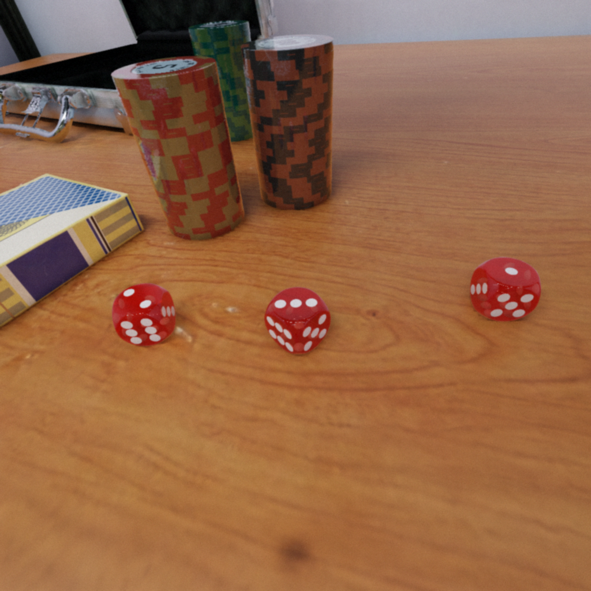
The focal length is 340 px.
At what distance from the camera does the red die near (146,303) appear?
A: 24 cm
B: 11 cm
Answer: B: 11 cm
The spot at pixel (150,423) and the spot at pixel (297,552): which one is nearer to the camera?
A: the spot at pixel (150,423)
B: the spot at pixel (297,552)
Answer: B: the spot at pixel (297,552)
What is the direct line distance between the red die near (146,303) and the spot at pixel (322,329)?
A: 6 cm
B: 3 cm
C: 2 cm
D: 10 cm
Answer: A: 6 cm
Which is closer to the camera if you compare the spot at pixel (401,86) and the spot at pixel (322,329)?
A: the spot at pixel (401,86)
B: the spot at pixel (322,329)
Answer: B: the spot at pixel (322,329)
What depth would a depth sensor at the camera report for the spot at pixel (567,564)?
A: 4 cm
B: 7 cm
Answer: B: 7 cm
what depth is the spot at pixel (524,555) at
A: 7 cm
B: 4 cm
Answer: A: 7 cm
